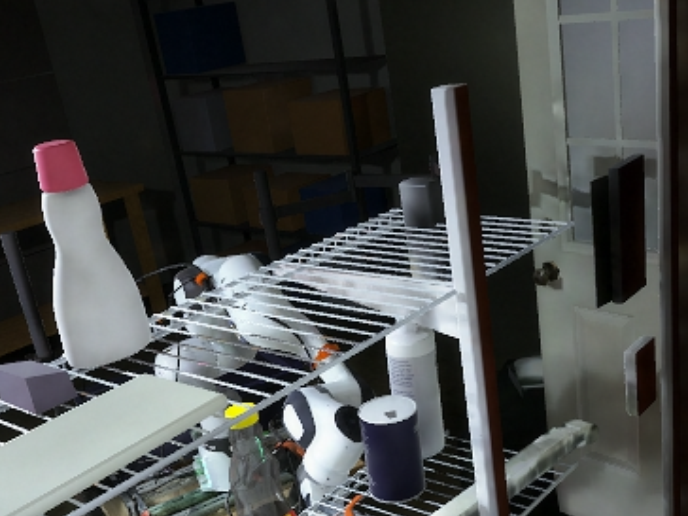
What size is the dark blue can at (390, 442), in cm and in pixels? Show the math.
Physical size ≈ 15.9 cm
Edge pixels: (385, 395), (398, 502)
Size in pixels = √((398 − 385)² + (502 − 395)²) = 108 px
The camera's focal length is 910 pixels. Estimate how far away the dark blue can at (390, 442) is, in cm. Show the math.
Depth = focal length × physical size / size in pixels = 910 × 15.9 / 108 = 134.0 cm
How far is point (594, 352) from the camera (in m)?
2.702
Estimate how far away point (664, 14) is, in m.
1.296
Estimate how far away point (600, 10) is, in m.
2.263
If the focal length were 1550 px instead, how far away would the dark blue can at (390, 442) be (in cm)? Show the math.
Depth = focal length × physical size / size in pixels = 1550 × 15.9 / 108 = 228.2 cm
